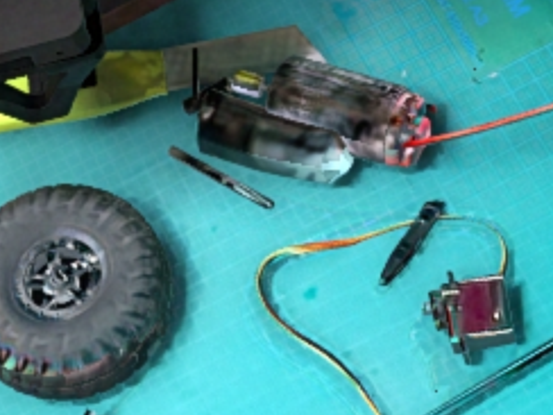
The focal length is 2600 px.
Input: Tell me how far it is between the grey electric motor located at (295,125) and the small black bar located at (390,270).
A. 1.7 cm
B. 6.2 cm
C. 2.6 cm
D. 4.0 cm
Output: B.
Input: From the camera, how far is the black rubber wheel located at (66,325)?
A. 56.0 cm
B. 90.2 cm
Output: B.
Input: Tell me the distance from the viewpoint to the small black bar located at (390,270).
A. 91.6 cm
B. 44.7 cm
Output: A.
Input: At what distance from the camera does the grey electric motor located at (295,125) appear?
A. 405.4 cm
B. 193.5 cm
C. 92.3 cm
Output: C.
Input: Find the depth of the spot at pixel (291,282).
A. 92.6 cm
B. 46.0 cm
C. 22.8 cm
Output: A.
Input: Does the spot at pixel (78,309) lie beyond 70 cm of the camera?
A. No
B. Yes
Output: B.
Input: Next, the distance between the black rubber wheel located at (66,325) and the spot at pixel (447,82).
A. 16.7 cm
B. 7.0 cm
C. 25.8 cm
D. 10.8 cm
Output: A.
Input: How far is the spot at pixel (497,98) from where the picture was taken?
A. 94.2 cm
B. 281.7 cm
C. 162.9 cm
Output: A.
